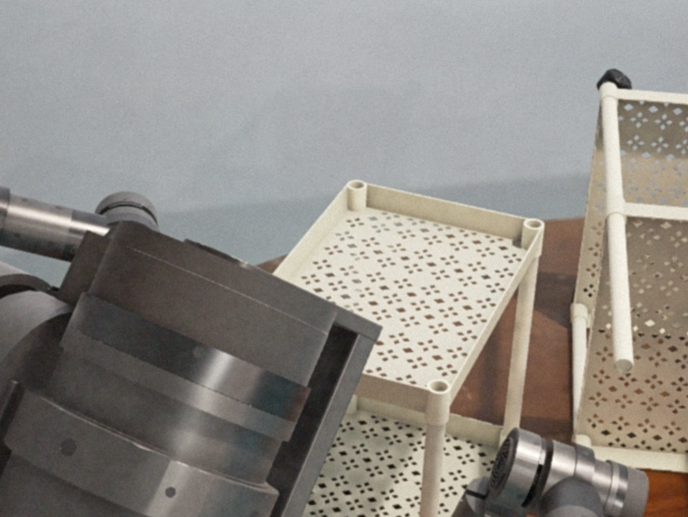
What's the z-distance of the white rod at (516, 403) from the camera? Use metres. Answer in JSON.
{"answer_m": 1.58}

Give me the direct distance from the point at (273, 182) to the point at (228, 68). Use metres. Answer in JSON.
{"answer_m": 0.25}

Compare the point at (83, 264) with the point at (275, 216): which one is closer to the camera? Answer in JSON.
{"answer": "point at (83, 264)"}

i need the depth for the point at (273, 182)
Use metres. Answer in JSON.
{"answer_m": 2.94}

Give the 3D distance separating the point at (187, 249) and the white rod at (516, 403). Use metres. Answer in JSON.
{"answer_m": 1.04}

